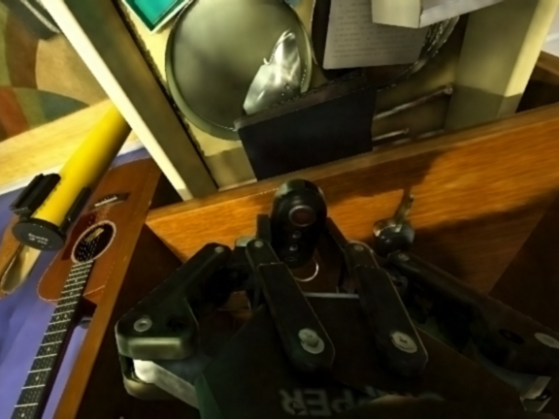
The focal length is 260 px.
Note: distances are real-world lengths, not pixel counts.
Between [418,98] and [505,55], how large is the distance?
7.7cm

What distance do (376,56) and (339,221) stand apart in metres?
0.152

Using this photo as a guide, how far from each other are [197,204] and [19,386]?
781 mm

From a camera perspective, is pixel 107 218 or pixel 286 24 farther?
pixel 107 218

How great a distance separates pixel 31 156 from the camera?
130.3cm

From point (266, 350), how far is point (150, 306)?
3.8 cm

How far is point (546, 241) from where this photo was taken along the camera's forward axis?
264 mm

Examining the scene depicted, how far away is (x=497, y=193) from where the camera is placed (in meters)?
0.234

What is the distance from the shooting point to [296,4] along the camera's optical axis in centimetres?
21.8

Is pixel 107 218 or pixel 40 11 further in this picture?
pixel 40 11

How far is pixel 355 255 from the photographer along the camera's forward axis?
0.123 metres

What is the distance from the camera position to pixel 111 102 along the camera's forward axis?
1.163 metres

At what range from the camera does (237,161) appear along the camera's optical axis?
32.3 centimetres

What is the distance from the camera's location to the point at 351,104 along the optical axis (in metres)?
0.237

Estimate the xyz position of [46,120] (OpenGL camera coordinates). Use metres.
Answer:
(-1.187, 0.449, -1.170)

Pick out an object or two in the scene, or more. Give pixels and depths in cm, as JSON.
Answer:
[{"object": "car key fob", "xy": [306, 221], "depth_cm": 14.7}, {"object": "small teal box", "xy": [146, 16], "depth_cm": 20.5}, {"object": "dark booklet", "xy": [321, 134], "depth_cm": 25.8}, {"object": "yellow stanchion post", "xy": [48, 219], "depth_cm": 32.7}]

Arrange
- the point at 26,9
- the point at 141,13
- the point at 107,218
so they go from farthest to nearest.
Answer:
the point at 26,9
the point at 107,218
the point at 141,13

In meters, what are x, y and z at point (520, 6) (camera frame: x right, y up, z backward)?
(0.157, 0.135, -0.197)
